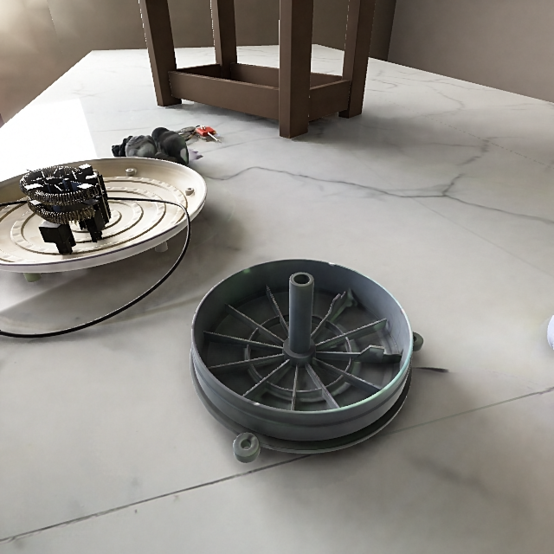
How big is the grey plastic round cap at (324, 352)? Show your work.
Real size ≈ 12.0 cm
Edges: (190, 371), (423, 339)
Size in pixels = √((423 − 190)² + (371 − 339)²) = 235 px
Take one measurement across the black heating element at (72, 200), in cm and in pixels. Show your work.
Real size ≈ 5.1 cm
Edges: (39, 215), (105, 186)
Size in pixels = √((105 − 39)² + (215 − 186)²) = 72 px
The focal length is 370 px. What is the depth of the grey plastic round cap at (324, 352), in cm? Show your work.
Depth = focal length × real size ÷ size in pixels = 370 × 12.0 ÷ 235 = 18.9 cm
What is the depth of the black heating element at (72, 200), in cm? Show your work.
Depth = focal length × real size ÷ size in pixels = 370 × 5.1 ÷ 72 = 26.2 cm
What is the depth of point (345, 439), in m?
0.152
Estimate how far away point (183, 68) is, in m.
0.687
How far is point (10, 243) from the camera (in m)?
0.282
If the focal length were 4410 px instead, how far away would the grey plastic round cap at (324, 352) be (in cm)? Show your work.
Depth = focal length × real size ÷ size in pixels = 4410 × 12.0 ÷ 235 = 225.2 cm
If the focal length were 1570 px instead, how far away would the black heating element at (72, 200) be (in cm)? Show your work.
Depth = focal length × real size ÷ size in pixels = 1570 × 5.1 ÷ 72 = 111.2 cm
